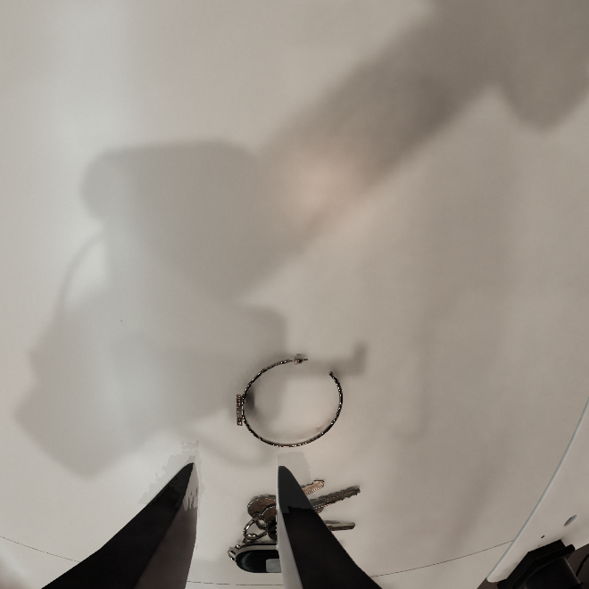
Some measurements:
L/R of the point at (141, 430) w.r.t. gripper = left
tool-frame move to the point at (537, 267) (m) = 0.16 right, then 0.05 up, then 0.08 forward
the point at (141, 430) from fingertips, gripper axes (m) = 0.07 left, then 0.05 down, then 0.08 forward
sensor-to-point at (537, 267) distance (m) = 0.16
